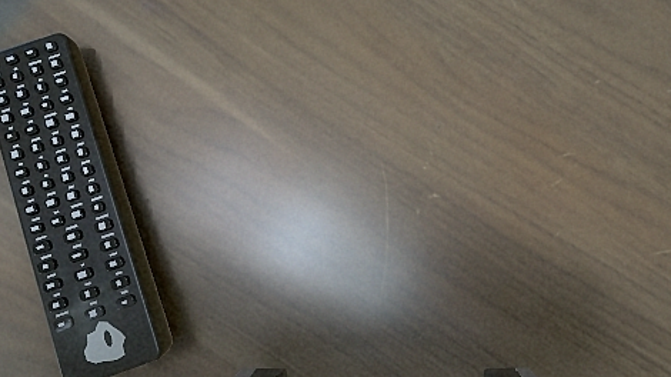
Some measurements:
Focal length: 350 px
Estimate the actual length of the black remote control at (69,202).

Estimated 16.4 cm.

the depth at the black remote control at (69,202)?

Maybe 16.5 cm.

